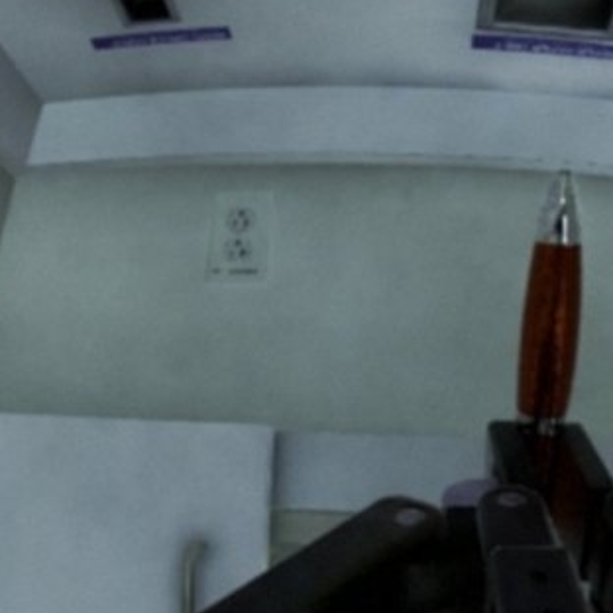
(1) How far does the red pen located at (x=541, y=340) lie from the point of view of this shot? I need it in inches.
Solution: 5.7
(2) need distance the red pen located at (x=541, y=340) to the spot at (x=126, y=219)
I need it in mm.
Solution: 794
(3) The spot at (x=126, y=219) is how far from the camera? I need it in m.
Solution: 0.879
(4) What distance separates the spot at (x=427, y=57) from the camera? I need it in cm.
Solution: 80.1
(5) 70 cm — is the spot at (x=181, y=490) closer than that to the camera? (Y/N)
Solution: Y.
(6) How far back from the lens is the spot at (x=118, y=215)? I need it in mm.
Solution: 883
